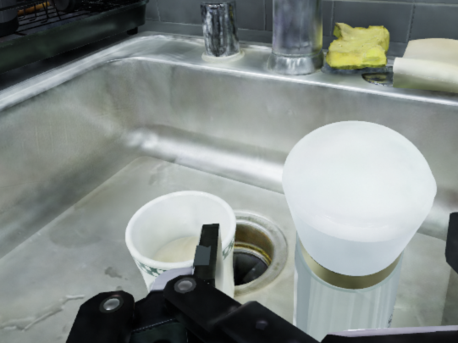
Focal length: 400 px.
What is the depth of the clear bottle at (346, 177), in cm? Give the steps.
Physical size ≈ 5.1 cm
Edge pixels: (286, 158), (432, 204)
Size in the image = √((432 - 286)² + (204 - 158)²) = 153 px
Depth = focal length × physical size / size in the image = 400 × 5.1 / 153 = 13.3 cm
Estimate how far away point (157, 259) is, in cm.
34.5
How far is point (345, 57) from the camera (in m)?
0.413
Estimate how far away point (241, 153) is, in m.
0.508
